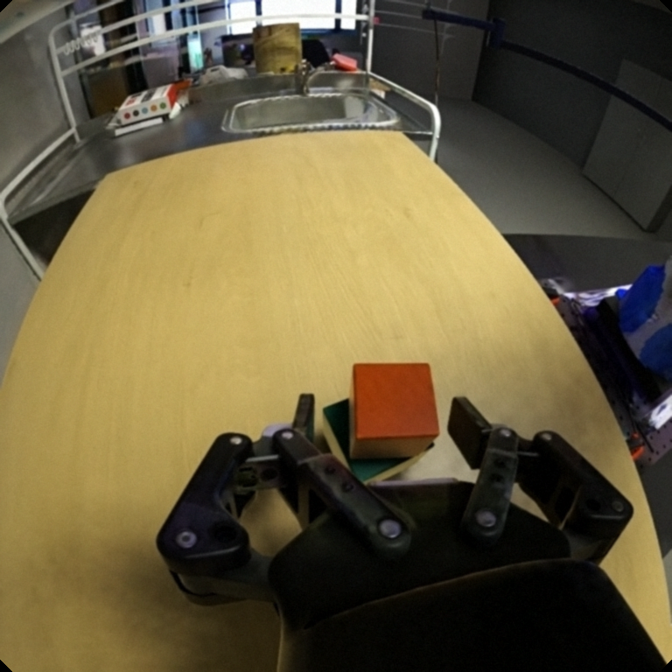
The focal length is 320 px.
In this photo, of the red block at <409, 421> and pixel <82, 256>, the more distant one is pixel <82, 256>.
In this photo, of the flat white box at <141, 124> and pixel <503, 465>, the more distant one is the flat white box at <141, 124>.
In this photo, of pixel <595, 436> and pixel <587, 305>, the more distant one is pixel <587, 305>.
Pixel <198, 205> sits 401 millimetres from the camera.
In this image, the depth of pixel <480, 250> is roughly 354 millimetres.
